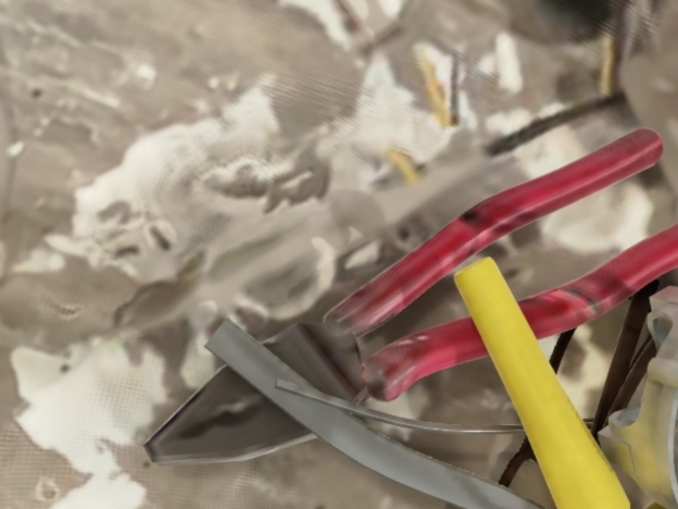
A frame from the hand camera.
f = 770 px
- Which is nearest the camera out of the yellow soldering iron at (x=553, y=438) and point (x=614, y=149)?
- That's the yellow soldering iron at (x=553, y=438).
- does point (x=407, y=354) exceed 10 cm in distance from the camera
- Yes.
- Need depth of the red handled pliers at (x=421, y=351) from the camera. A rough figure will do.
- Roughly 25 cm.
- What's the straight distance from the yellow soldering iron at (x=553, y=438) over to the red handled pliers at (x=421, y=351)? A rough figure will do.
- Around 5 cm.
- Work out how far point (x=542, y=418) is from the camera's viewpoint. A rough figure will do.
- About 23 cm from the camera.
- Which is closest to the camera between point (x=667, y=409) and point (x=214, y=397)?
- Point (x=667, y=409), it seems.
